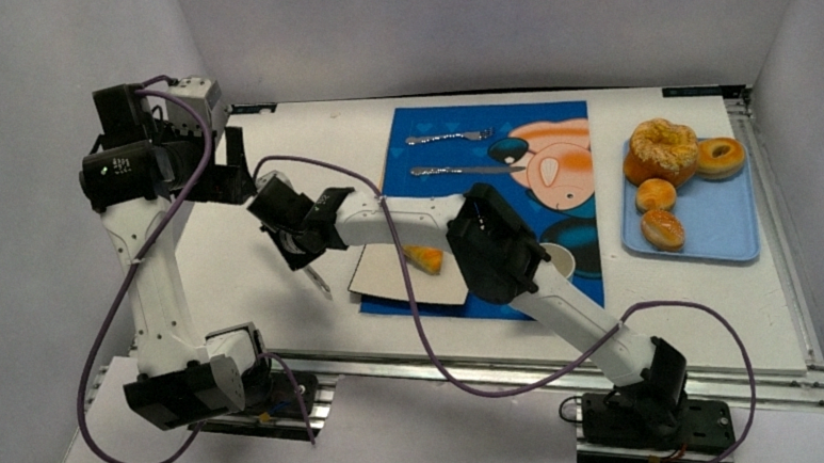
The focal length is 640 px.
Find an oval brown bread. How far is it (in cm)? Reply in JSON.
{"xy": [674, 239], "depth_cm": 109.9}
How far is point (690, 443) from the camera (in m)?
0.892
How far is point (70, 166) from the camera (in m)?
1.080
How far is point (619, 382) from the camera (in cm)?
83.4
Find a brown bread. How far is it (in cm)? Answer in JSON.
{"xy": [664, 160], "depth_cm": 114.7}
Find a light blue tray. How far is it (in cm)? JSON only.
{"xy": [723, 212], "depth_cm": 115.6}
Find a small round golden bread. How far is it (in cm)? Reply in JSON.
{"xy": [657, 189], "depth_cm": 115.7}
